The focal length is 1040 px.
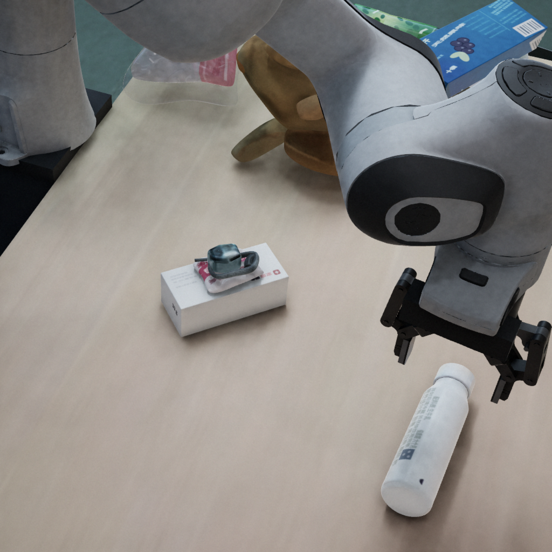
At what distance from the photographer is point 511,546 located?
0.974 meters

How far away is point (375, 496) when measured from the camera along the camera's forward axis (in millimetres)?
1002

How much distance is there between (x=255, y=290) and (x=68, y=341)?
20.8 centimetres

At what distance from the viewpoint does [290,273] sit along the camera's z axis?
120.7 centimetres

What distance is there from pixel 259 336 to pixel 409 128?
458 mm

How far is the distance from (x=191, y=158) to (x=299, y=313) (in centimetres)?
29.7

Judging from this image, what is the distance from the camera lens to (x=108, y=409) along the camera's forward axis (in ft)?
3.453

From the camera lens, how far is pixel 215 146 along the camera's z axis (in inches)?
53.60

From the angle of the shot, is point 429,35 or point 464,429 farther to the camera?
point 429,35

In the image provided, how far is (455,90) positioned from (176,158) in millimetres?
383

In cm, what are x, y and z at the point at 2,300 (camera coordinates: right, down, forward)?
(-30.2, 2.7, 114.7)

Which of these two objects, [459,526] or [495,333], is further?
[459,526]

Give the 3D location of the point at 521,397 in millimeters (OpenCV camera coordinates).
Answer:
(260, 129, 1100)

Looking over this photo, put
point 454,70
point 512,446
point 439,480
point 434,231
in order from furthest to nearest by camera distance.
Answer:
point 454,70 → point 512,446 → point 439,480 → point 434,231

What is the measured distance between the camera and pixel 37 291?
1160 millimetres

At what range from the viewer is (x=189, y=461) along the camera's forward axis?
1016 mm

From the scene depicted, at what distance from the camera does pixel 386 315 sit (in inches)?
36.85
